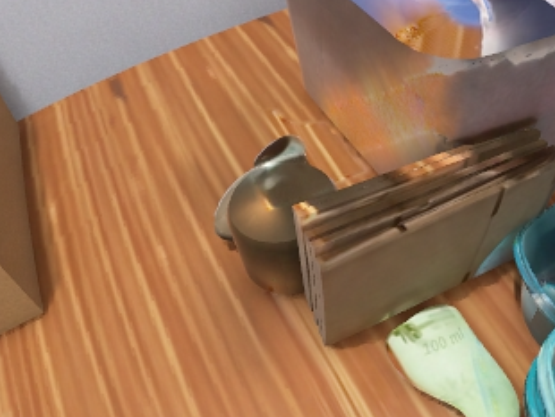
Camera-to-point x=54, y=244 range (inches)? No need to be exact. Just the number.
23
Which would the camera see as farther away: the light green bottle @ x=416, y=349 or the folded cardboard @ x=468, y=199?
light green bottle
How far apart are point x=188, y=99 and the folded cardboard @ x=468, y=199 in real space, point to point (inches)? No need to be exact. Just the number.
18
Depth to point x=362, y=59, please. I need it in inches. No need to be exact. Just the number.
18
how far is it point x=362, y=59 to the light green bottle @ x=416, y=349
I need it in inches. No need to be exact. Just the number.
10
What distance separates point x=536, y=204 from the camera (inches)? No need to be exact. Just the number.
16
